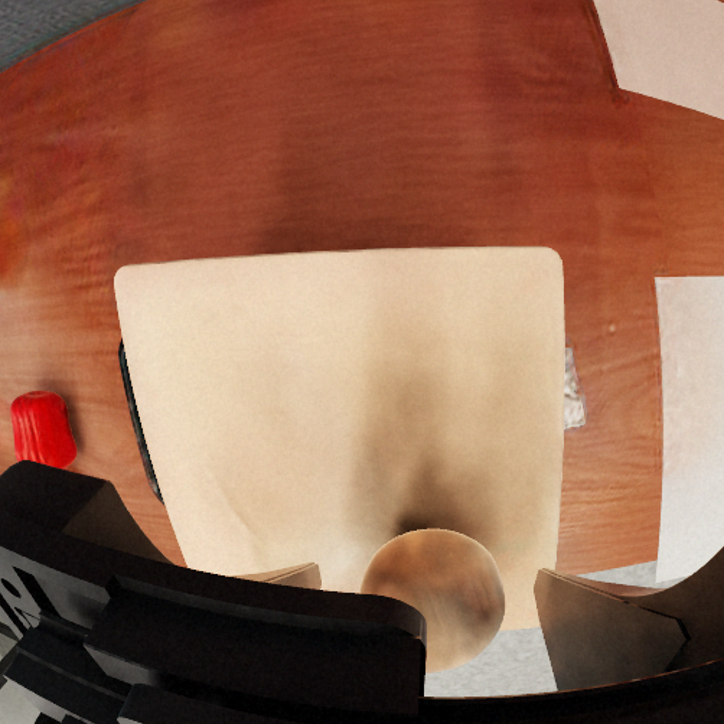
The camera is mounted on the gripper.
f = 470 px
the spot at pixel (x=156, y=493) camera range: 9.8 inches
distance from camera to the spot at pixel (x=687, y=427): 9.2 inches
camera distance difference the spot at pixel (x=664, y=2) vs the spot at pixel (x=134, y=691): 5.6 inches
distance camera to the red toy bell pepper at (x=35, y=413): 10.4 inches
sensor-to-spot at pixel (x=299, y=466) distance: 6.4 inches
